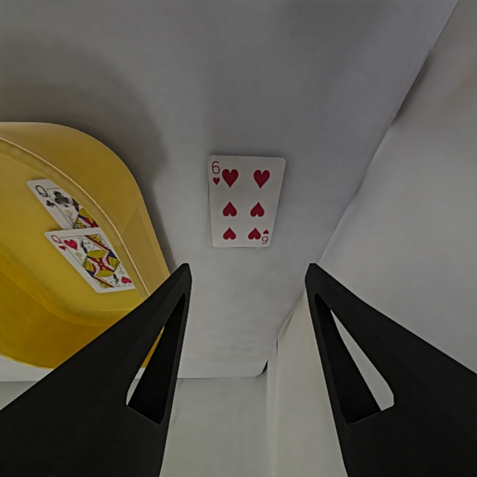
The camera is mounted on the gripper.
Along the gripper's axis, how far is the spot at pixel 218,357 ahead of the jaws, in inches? about 2.7 in
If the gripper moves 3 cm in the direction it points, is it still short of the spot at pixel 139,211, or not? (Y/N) Y
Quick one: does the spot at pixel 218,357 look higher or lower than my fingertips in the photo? lower
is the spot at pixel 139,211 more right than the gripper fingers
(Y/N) N
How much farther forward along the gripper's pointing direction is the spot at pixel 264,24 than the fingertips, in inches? about 2.8 in
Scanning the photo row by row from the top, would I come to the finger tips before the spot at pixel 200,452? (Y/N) Y
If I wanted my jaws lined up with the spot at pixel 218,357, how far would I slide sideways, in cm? 4.5 cm left
